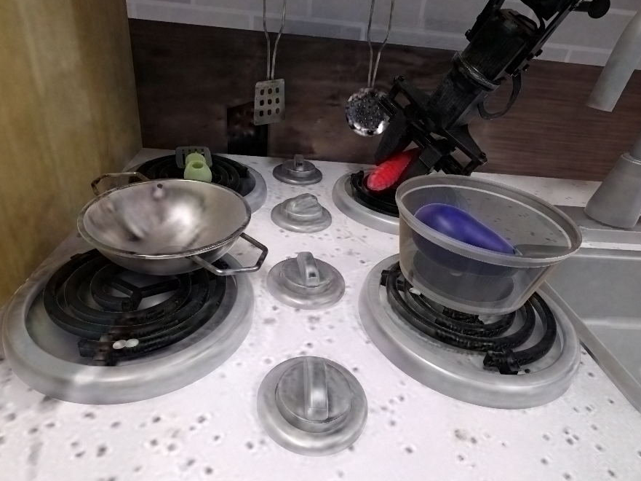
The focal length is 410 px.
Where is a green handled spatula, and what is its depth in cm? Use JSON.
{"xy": [201, 164], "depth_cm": 34.4}
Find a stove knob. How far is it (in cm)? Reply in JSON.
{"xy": [316, 388], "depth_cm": 18.4}
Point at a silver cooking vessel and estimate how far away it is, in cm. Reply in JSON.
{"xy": [145, 221], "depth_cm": 27.4}
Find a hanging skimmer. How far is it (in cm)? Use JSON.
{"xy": [355, 127], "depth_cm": 40.5}
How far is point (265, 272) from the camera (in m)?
0.289
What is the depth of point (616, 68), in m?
0.294
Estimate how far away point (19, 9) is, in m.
0.234
